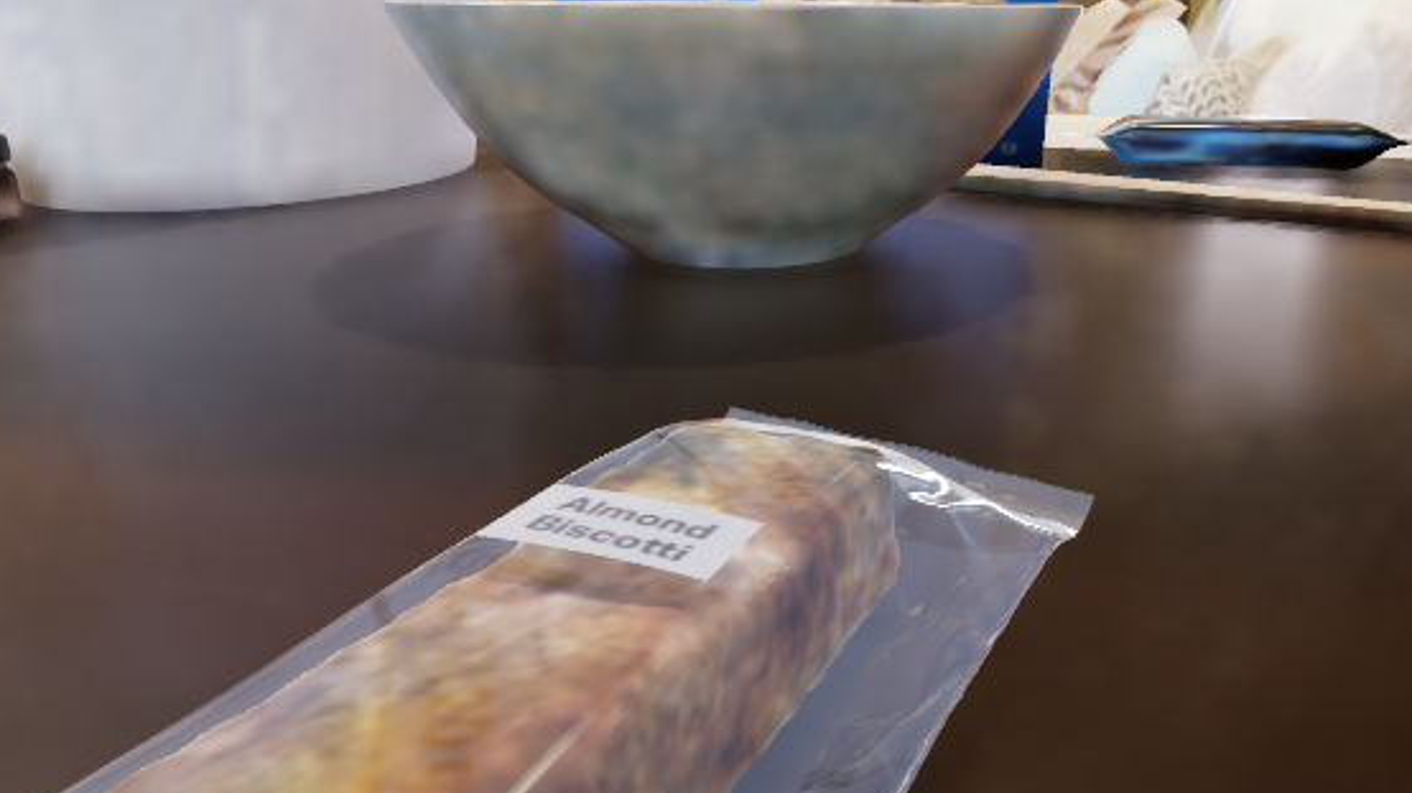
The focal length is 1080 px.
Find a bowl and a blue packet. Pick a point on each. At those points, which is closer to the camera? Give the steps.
Bowl: pixel (651, 126), depth ~ 21.0 cm
Blue packet: pixel (1331, 141), depth ~ 39.6 cm
Comparison: 21.0 < 39.6
Closer: bowl
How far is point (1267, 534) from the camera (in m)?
0.13
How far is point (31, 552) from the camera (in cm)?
12.6
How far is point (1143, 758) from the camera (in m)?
0.09
